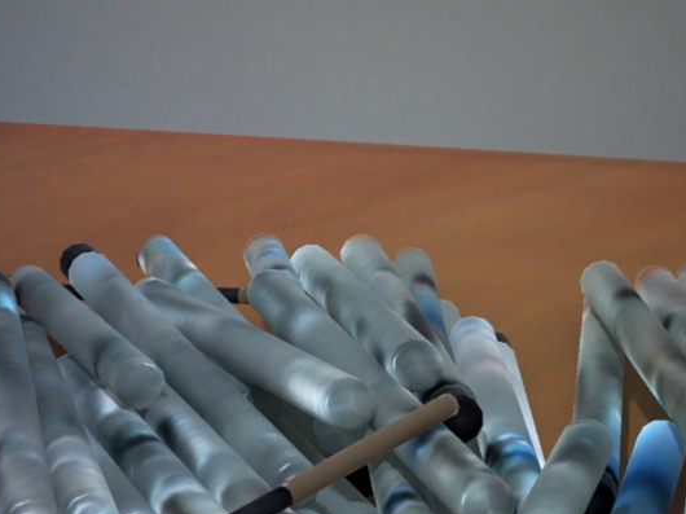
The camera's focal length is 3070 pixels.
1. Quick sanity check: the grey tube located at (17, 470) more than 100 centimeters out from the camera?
No
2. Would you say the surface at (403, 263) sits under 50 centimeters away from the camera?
No
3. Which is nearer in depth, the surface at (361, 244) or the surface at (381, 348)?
The surface at (381, 348)
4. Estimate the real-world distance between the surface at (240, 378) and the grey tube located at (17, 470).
8.4 centimeters
